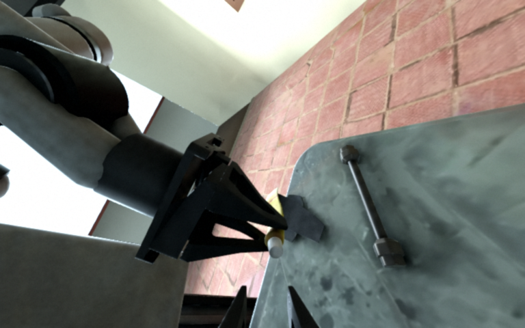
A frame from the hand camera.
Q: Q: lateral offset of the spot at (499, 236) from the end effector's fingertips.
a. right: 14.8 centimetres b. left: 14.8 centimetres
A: a
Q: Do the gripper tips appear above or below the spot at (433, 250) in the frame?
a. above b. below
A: b
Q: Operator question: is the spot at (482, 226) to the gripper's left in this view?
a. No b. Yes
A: a
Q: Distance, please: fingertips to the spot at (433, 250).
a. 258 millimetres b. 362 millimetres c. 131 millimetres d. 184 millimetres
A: c
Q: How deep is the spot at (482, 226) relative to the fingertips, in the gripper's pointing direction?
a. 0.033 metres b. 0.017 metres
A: b
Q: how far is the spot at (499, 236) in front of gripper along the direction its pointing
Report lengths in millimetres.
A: 10 millimetres
